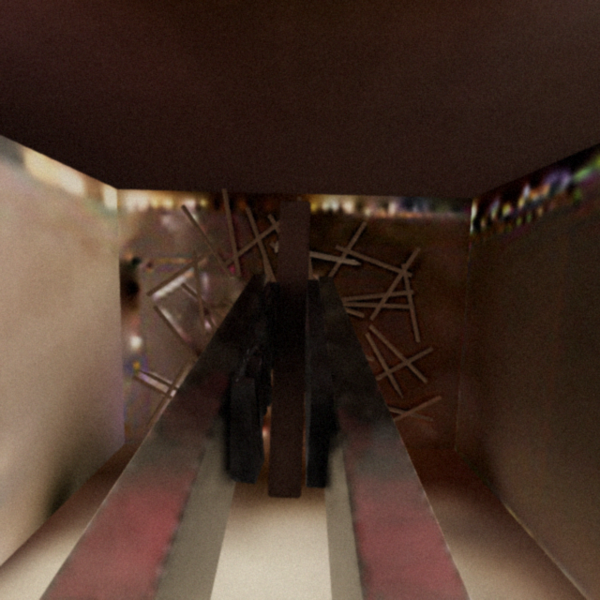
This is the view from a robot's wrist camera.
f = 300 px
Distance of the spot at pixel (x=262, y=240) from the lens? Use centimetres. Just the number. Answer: 12.4
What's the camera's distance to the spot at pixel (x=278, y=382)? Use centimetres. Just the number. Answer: 8.2
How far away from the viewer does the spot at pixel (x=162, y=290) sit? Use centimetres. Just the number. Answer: 12.5
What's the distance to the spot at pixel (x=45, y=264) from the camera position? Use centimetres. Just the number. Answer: 8.9
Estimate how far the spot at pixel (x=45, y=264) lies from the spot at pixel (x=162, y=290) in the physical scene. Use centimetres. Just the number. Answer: 4.1
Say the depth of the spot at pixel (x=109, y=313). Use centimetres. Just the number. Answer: 11.9
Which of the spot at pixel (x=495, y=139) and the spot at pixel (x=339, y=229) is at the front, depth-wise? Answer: spot at pixel (x=495, y=139)
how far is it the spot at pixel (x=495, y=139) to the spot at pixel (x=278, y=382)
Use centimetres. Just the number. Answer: 8.1
